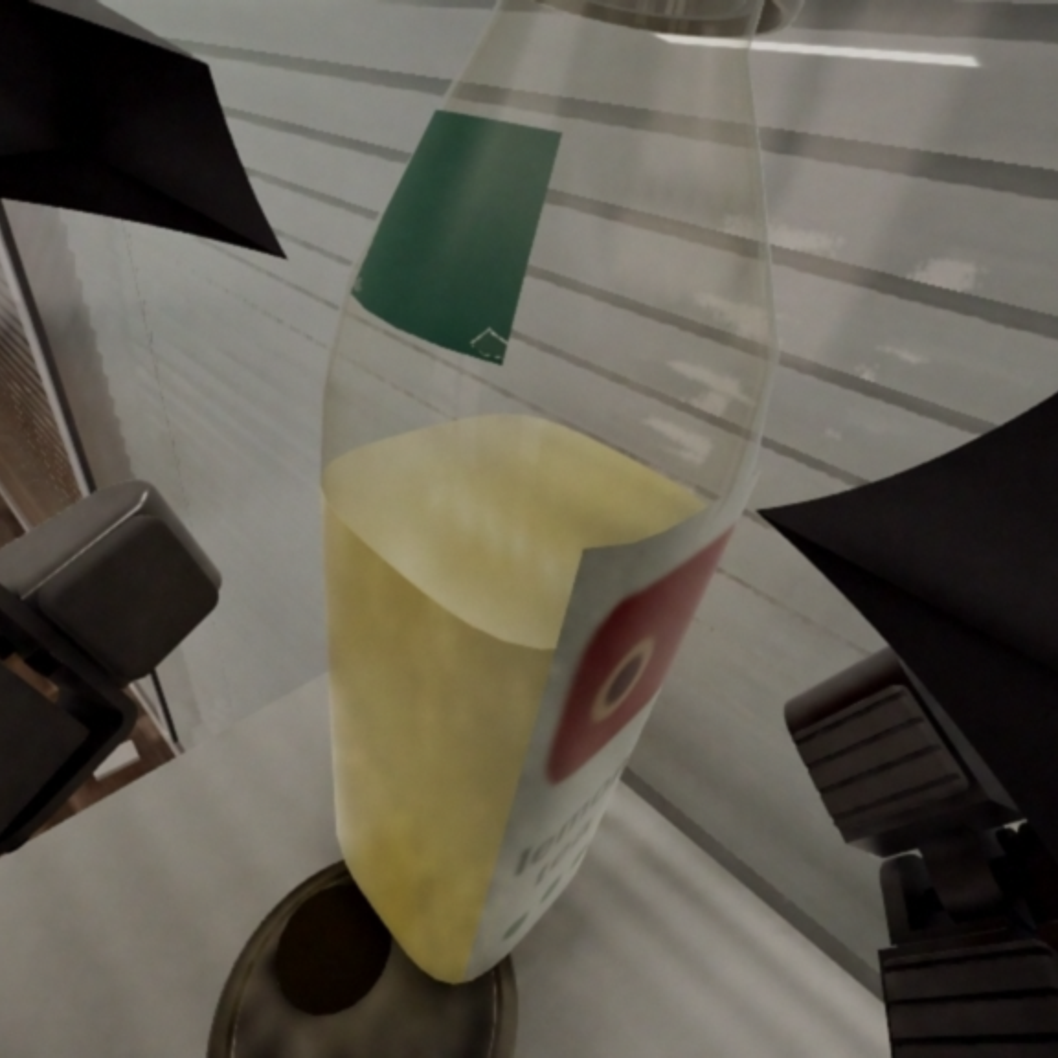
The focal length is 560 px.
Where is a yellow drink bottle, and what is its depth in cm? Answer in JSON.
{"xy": [533, 225], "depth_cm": 5.2}
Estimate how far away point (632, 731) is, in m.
0.108
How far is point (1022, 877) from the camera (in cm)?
7.3
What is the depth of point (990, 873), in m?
0.074
